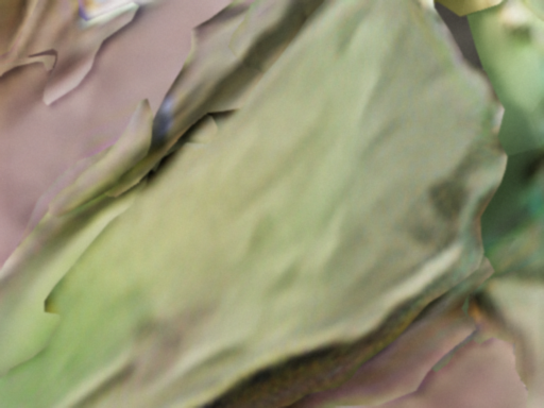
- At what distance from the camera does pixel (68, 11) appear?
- 0.793 m
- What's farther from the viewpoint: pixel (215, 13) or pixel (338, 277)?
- pixel (215, 13)
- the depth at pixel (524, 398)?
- 0.613 m
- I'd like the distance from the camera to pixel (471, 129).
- 0.622 m
